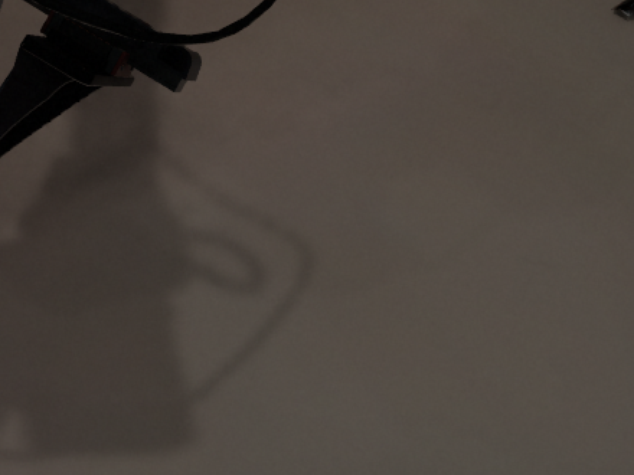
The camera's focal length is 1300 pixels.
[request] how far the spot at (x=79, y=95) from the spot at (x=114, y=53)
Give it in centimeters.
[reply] 4.2
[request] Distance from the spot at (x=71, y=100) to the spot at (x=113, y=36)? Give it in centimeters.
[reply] 4.2
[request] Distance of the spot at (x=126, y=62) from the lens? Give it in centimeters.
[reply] 48.4
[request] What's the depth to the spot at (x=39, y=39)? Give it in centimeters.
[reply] 46.9
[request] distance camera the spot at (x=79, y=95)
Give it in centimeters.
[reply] 51.5
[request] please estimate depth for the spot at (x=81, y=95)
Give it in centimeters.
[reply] 51.5
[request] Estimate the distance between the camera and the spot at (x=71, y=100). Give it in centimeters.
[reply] 51.5
